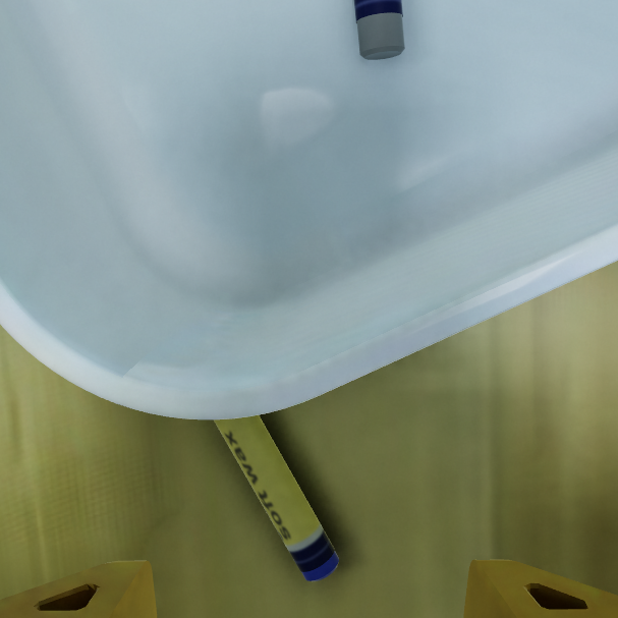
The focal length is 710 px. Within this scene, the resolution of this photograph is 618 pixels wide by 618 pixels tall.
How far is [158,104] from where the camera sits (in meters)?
0.17

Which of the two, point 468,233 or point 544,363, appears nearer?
point 468,233

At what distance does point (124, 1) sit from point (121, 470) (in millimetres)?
118

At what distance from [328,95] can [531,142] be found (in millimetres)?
48

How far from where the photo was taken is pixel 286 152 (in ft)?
0.55

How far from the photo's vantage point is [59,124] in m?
0.16

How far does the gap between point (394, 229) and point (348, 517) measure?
0.249 ft

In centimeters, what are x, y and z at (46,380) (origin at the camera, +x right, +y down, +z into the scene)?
(-7.0, 1.9, 18.7)

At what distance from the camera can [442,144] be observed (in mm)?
164

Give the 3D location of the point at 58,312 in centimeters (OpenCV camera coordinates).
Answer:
(-4.5, 0.1, 12.6)

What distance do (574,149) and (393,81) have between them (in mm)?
44

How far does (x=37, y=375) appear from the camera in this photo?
18.7 cm

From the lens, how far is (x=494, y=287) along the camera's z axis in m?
0.11

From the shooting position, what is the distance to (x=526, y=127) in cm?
16.1

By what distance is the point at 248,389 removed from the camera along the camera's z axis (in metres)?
0.12

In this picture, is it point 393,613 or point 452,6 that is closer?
point 452,6

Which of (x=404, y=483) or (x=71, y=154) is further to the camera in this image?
(x=404, y=483)
